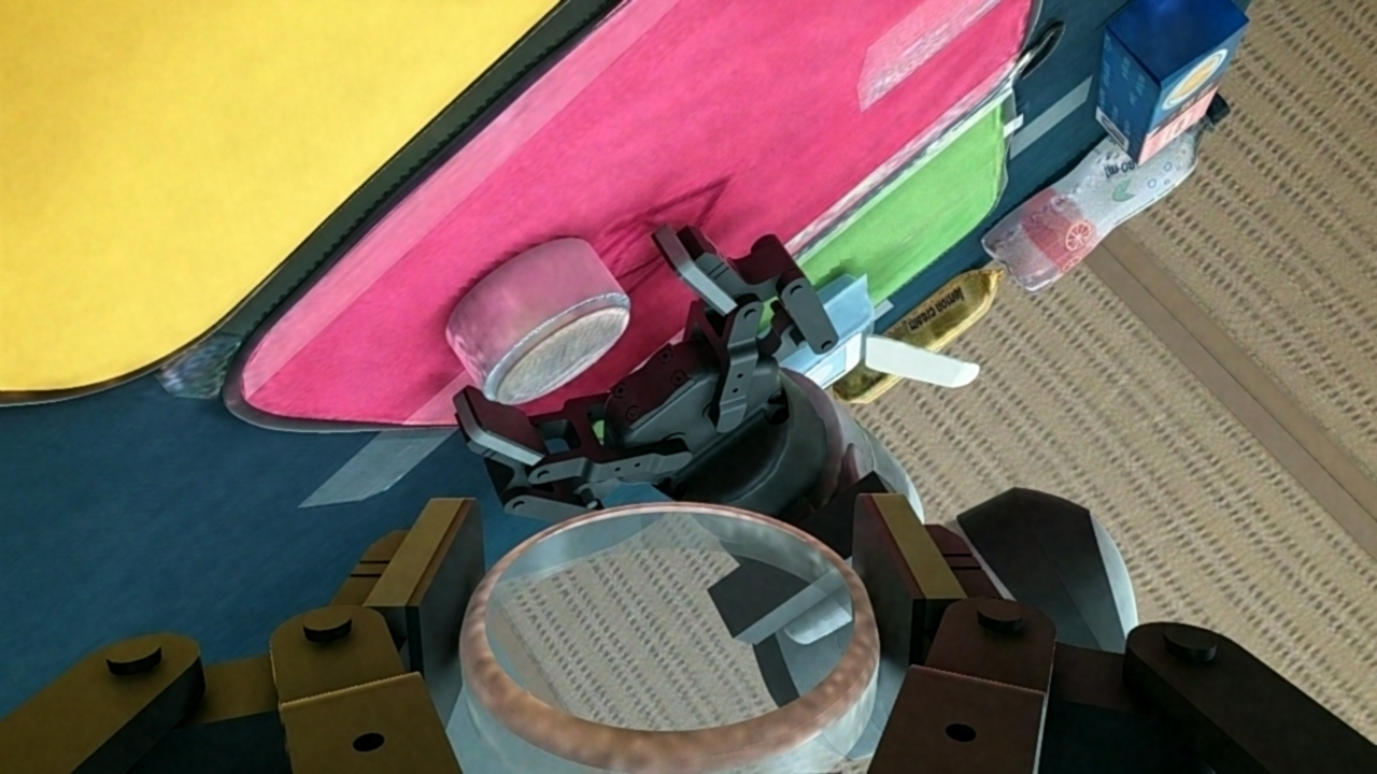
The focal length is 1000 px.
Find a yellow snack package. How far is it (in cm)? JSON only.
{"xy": [930, 331], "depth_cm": 95.4}
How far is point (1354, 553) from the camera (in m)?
1.200
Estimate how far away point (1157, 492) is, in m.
1.254
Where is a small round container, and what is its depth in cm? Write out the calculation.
Position in the image: (525, 340)
Opposite edges: (467, 371), (608, 270)
Apparent span = √((608 − 467)² + (371 − 270)²) = 173 px
Actual span ≈ 5.6 cm
Distance from the camera = focal length × actual span / apparent span = 1000 × 5.6 / 173 = 32.4 cm
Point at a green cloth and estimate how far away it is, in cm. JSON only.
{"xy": [923, 224], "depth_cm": 65.1}
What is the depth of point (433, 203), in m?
0.259
